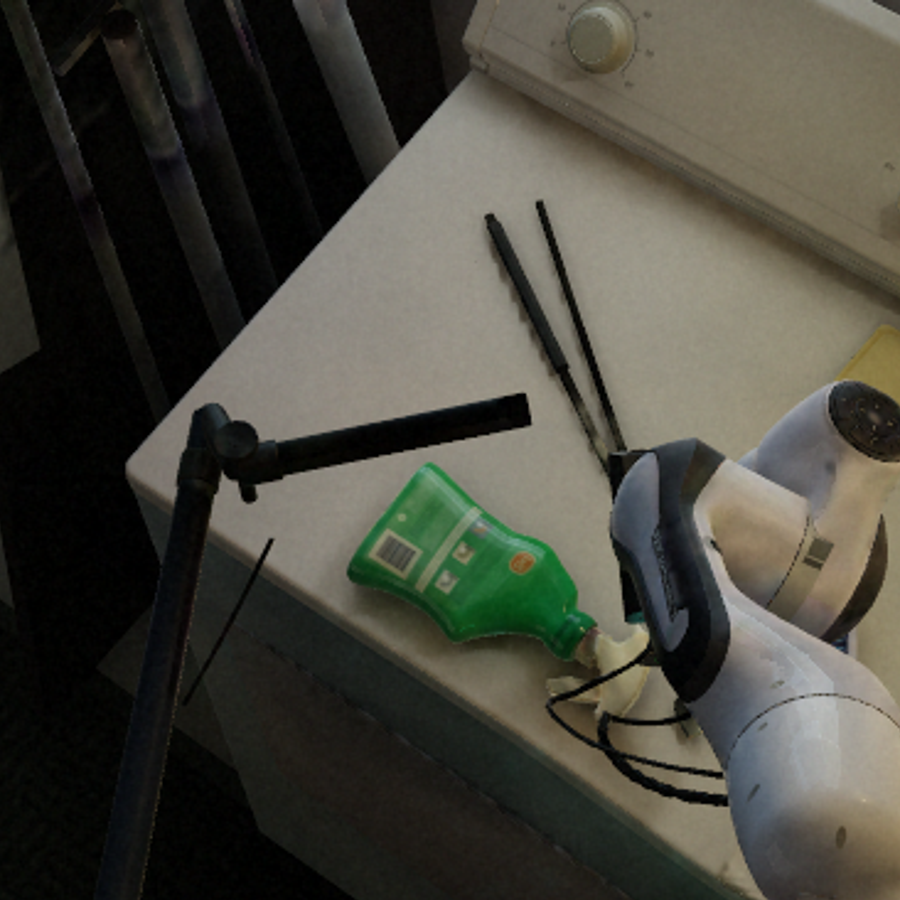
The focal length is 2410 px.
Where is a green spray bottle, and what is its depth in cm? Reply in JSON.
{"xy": [522, 596], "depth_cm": 198.6}
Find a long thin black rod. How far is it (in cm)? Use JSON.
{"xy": [534, 308], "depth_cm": 213.6}
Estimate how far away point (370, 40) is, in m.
3.049
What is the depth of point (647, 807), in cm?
194.8
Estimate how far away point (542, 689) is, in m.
2.000
